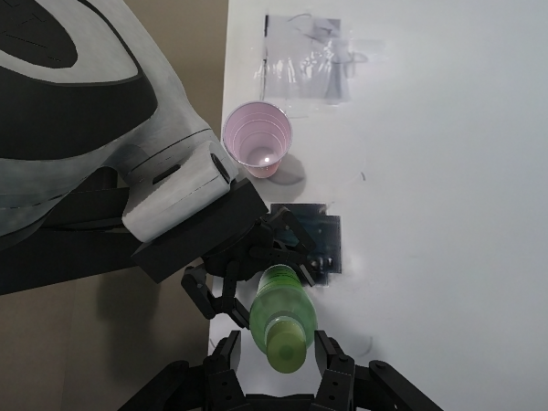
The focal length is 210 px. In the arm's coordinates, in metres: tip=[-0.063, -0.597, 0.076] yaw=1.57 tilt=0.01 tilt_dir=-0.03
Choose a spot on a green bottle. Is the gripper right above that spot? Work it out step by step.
Green bottle: at (272, 304)
Going straight down, the gripper lands at: (276, 296)
Offset right in the image ≈ -0.004 m
Offset up in the image ≈ 0.022 m (measured in the arm's xy plane; from this camera angle, the point appears below the landing spot)
Image right, in the arm's axes = (cos(yaw), sin(yaw)) = (cos(1.57), sin(1.57)) = (0.001, 1.000)
Image up, in the arm's axes = (-sin(yaw), cos(yaw)) = (-1.000, 0.001)
Move = offset right × image right + offset up × image up = -0.004 × (0.001, 1.000) + 0.022 × (-1.000, 0.001) = (-0.022, -0.004) m
Goal = tip + move = (-0.063, -0.597) + (-0.022, -0.004) = (-0.085, -0.601) m
Length of the move = √((-0.022)² + (-0.004)²) = 0.022 m
Lined up (within 0.02 m)? 0.022 ≥ 0.02, so no
